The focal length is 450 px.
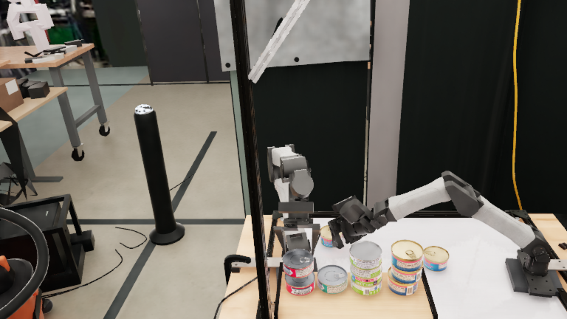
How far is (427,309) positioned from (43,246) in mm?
1913

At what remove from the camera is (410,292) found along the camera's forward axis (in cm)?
120.9

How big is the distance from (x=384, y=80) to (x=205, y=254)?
1.591m

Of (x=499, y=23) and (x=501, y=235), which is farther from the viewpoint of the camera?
(x=499, y=23)

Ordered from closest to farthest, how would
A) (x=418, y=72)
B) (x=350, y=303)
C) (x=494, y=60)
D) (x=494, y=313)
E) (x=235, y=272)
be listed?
1. (x=350, y=303)
2. (x=494, y=313)
3. (x=235, y=272)
4. (x=418, y=72)
5. (x=494, y=60)

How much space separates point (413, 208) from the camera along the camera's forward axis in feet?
4.556

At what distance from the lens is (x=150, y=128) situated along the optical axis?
2.710 m

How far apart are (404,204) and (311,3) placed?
4.301ft

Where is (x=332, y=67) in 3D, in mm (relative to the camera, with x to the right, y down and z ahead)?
(268, -501, 2455)

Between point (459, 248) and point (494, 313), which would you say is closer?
point (494, 313)

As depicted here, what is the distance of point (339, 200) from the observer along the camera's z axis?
2.857 meters

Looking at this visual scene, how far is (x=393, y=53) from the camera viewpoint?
2.365 meters

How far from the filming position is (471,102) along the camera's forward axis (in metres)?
2.574

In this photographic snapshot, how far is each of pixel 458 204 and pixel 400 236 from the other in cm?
39.7

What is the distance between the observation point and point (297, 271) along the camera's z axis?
3.929ft

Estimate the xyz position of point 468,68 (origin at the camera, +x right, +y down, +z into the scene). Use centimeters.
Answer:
(100.9, -49.7, 245.4)

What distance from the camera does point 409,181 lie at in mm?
2622

